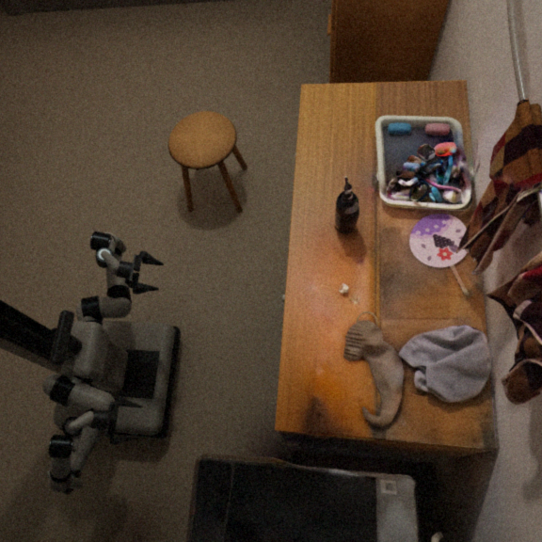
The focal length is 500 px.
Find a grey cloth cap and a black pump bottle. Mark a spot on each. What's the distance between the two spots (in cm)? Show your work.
Grey cloth cap: pixel (466, 369), depth ≈ 127.7 cm
Black pump bottle: pixel (342, 216), depth ≈ 146.2 cm
Offset across the image ≈ 49.2 cm
Depth offset = 146.2 − 127.7 = 18.5 cm
Total distance = √(offset across the image² + depth offset²) = √(49.2² + 18.5²) = 52.6 cm
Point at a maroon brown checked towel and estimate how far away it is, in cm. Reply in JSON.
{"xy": [501, 203], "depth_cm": 106.4}
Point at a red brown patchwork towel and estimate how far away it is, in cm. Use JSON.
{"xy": [536, 312], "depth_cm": 85.9}
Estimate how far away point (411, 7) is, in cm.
204.1
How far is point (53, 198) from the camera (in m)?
2.808
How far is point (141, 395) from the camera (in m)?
2.070
